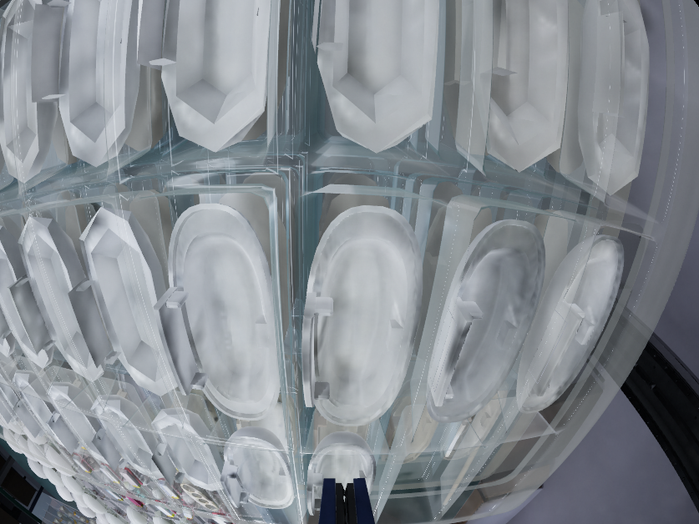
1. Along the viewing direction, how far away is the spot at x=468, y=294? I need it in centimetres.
About 7.8 cm
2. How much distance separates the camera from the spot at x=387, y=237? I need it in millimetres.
About 62 mm
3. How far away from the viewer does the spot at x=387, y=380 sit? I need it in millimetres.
About 79 mm
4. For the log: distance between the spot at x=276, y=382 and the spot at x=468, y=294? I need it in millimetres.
About 54 mm
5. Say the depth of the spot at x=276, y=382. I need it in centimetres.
About 7.5 cm
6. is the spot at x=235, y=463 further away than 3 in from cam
Yes
